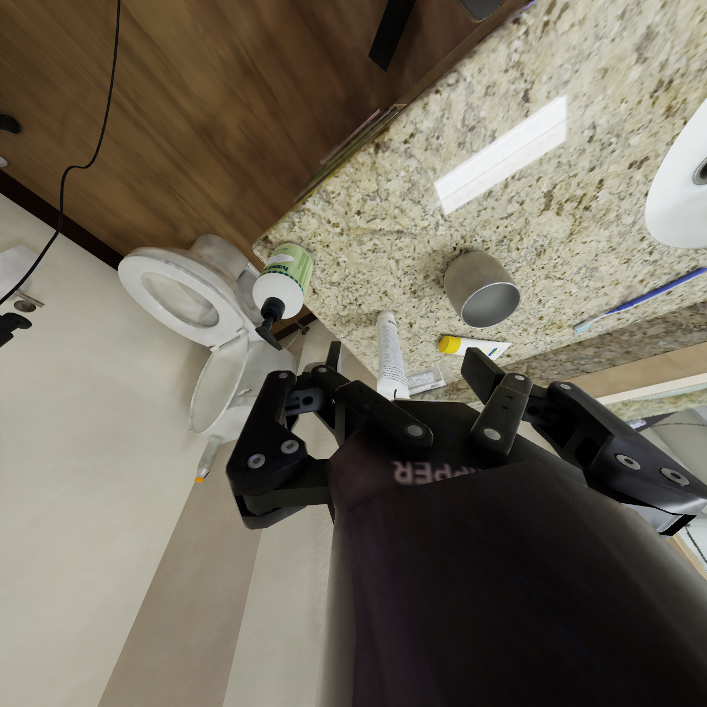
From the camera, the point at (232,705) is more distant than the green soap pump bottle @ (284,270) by 8.2 in.
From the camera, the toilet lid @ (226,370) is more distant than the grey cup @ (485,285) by 26.7 in.
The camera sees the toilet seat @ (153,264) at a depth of 32.4 in.
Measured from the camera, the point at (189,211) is 42.3 in away.
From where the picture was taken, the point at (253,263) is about 49.4 in away.
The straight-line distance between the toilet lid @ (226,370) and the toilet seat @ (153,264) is 18.0 in.
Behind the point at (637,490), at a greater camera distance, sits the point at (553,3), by 5.6 in.
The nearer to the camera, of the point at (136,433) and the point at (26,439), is the point at (26,439).
